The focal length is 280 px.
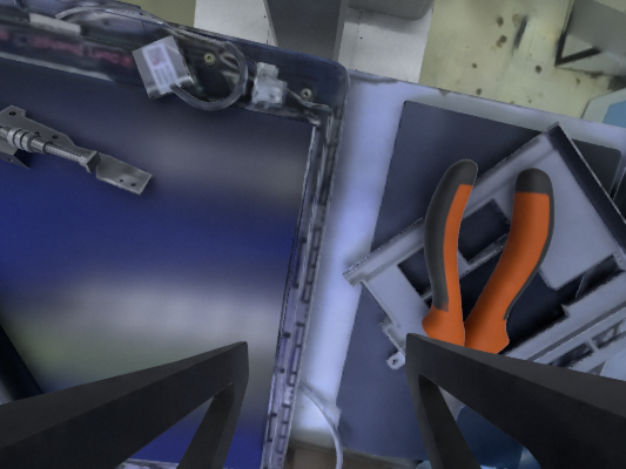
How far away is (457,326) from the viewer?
0.454 feet

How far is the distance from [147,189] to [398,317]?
0.501ft

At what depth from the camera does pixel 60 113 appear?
0.478 feet

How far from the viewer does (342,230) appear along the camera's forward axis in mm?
165

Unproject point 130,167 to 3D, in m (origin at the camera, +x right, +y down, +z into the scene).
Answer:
(-0.090, -0.034, 0.148)

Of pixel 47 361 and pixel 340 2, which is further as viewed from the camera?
pixel 340 2

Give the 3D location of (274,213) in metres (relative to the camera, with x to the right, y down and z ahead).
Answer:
(-0.020, -0.011, 0.152)

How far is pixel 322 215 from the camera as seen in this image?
0.15 metres

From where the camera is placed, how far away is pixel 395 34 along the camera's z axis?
608mm

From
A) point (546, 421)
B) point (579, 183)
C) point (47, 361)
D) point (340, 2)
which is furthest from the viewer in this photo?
point (340, 2)

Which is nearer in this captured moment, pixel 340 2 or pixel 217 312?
pixel 217 312

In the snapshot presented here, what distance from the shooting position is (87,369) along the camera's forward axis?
0.17m

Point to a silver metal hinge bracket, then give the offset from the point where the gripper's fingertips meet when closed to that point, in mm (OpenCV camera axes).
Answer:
(7, 149), offset (-144, -81, 41)

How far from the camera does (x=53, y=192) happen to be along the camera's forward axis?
0.497 feet

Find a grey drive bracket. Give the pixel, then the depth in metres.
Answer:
(578, 239), 0.144 metres

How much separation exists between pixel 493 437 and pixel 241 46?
0.916ft

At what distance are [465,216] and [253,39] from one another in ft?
2.15

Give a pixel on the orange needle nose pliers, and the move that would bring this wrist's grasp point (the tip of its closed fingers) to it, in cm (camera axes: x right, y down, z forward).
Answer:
(438, 321), offset (6.0, 0.3, 4.2)

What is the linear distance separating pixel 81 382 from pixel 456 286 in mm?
210

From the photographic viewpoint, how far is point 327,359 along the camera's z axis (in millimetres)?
179
